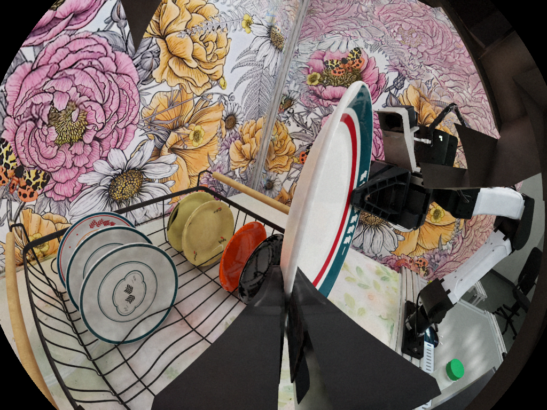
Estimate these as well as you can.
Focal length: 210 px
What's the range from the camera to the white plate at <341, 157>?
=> 5.5 inches
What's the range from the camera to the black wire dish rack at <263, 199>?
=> 16.7 inches
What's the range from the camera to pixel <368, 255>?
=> 29.4 inches
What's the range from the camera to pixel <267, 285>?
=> 2.7 inches
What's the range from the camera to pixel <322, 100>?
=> 27.3 inches
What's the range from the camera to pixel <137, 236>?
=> 10.8 inches
